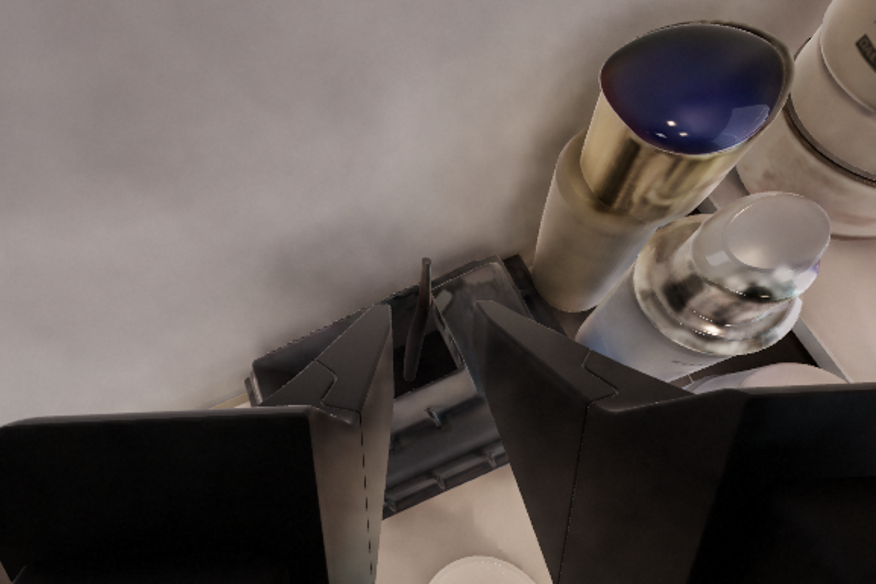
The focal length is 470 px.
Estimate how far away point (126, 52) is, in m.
0.092
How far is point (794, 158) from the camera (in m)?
0.149
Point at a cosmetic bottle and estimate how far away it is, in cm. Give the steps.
Position in the image: (690, 276)
Opposite edges: (681, 218), (729, 357)
Span in pixels = √((729 - 681)² + (357 - 218)²) = 147 px
Physical span ≈ 4.5 cm
Distance from the camera = focal length · physical span / span in pixels = 470 · 4.5 / 147 = 14.4 cm
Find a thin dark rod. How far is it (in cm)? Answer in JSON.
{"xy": [416, 325], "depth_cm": 15.8}
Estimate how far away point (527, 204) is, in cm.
22.3
